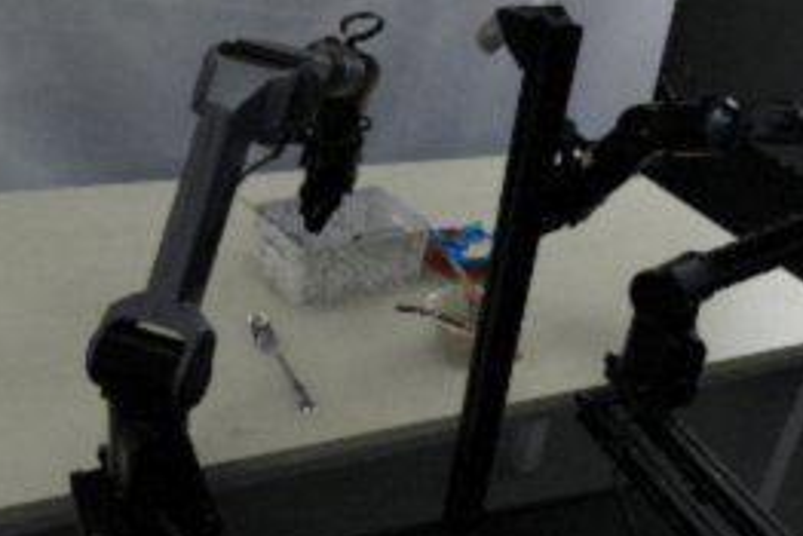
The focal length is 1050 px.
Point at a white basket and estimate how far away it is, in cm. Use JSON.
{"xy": [317, 283], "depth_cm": 136.6}
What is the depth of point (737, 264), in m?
1.109
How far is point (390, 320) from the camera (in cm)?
138.3
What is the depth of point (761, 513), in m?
1.147
